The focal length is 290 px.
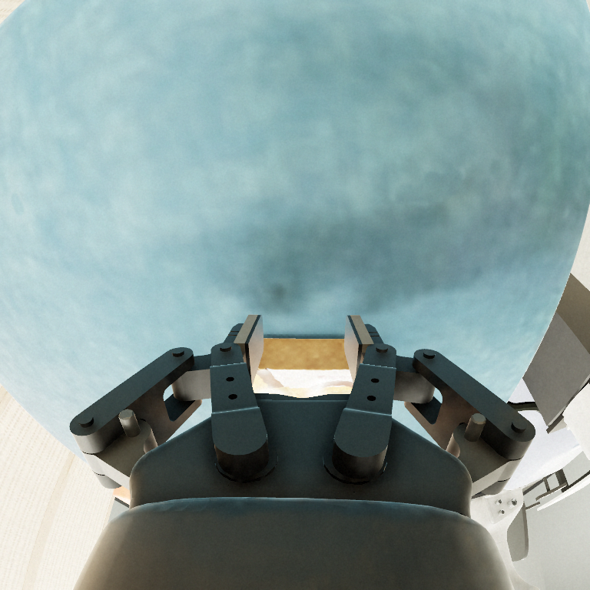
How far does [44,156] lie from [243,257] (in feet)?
0.470

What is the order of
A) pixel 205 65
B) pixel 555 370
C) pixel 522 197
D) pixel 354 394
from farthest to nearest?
1. pixel 555 370
2. pixel 522 197
3. pixel 205 65
4. pixel 354 394

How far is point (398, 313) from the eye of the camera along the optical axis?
176mm

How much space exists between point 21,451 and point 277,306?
1.153 metres

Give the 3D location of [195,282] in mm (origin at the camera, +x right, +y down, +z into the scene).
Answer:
(-59, -7, 167)

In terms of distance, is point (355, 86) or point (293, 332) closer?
point (355, 86)

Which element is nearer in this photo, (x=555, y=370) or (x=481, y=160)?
(x=481, y=160)

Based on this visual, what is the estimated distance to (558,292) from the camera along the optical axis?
0.161 meters

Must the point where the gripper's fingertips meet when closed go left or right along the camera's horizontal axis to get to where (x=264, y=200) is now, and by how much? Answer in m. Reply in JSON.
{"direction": "left", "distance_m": 0.020}

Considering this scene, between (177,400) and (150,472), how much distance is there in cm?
5.7

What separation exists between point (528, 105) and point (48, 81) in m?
0.261

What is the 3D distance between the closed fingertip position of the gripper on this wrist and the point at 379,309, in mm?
53

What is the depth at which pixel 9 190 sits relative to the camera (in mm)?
126

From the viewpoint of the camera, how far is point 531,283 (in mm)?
158

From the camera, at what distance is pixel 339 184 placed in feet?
0.434

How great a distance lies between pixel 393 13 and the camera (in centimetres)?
8.1

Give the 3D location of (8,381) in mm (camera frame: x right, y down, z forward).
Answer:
(-433, 130, 278)

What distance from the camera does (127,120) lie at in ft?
0.367

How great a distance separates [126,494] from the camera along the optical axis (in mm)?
390

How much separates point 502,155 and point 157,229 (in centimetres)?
19.1

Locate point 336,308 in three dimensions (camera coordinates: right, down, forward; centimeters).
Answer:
(2.5, 0.8, 17.5)

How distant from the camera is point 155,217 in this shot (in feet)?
0.471

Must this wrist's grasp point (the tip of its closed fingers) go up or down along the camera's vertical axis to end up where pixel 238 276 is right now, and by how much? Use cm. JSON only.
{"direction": "up", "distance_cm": 3.1}

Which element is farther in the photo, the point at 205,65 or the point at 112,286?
the point at 112,286

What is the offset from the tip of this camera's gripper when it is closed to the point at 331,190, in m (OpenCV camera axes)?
(0.013, -0.071, -0.019)

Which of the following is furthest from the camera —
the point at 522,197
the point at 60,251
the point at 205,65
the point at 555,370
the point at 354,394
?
the point at 555,370

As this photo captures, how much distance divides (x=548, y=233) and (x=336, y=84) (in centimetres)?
15.7
